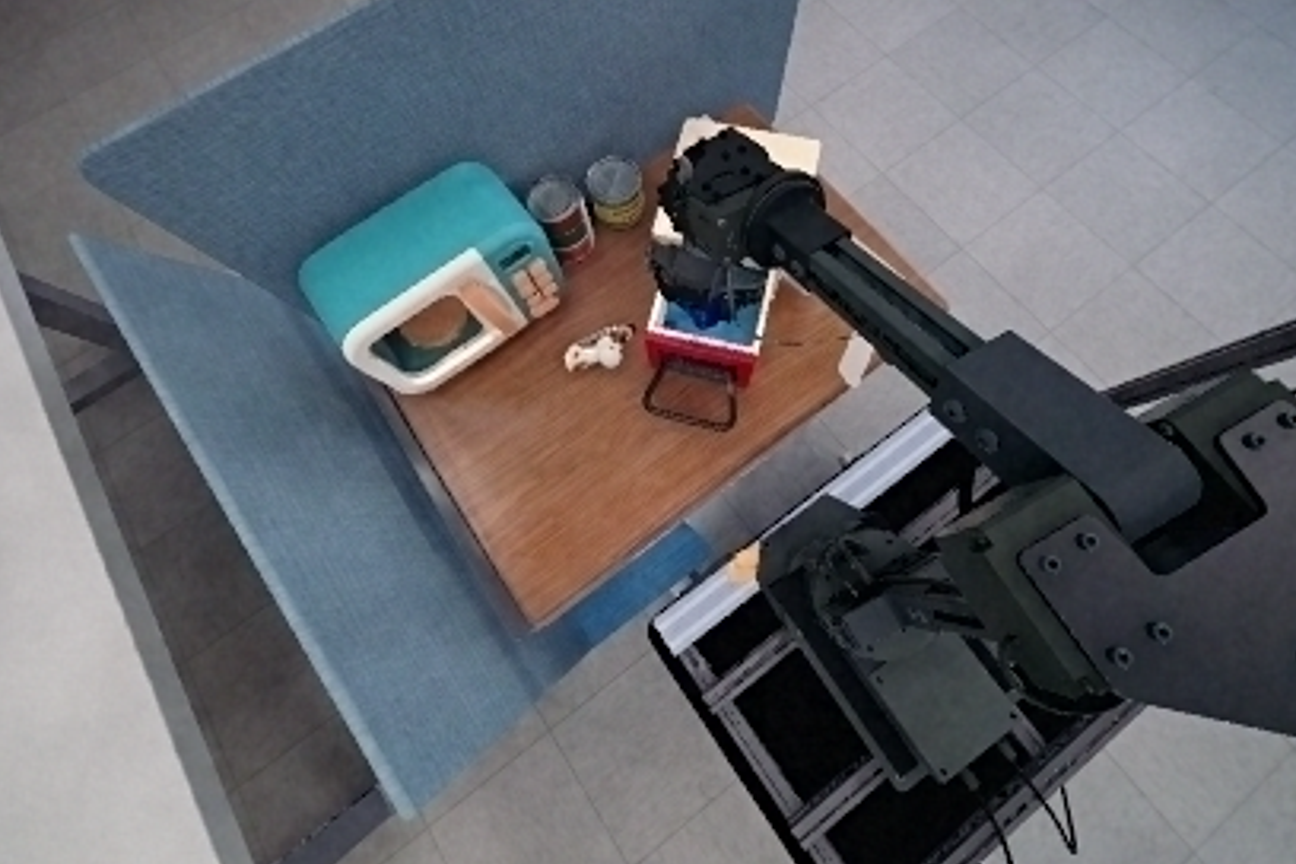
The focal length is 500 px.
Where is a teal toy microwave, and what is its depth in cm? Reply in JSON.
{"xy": [484, 274], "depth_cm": 47.1}
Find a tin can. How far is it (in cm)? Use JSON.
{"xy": [617, 192], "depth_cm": 57.5}
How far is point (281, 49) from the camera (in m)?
0.347
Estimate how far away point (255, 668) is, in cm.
112.8
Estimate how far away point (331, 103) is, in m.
0.390
